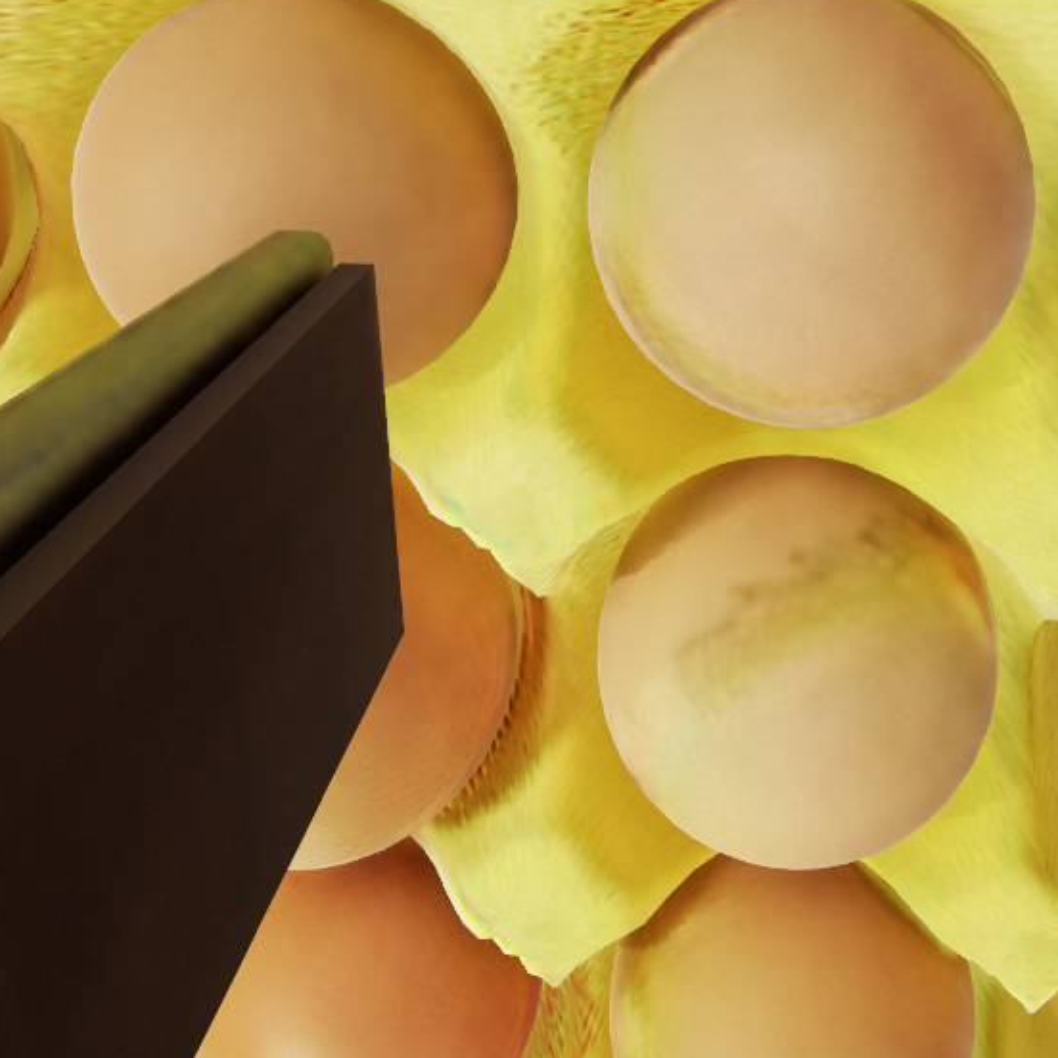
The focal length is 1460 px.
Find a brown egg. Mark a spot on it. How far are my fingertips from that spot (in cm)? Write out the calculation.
Where the fingertips would meet: pixel (766, 456), depth ≈ 8.8 cm
Brown egg: pixel (846, 725), depth ≈ 13.7 cm
Forward = object depth - fingertip depth = 13.7 - 8.8 = 4.9 cm
Right of the fingertips ≈ 0.9 cm
Down from the fingertips ≈ 2.8 cm
Total distance = √(forward² + right² + down²) = √(4.9² + 0.9² + 2.8²) = 5.7 cm
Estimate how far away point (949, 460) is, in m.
0.144
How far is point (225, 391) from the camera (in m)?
0.064
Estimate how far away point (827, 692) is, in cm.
13.7
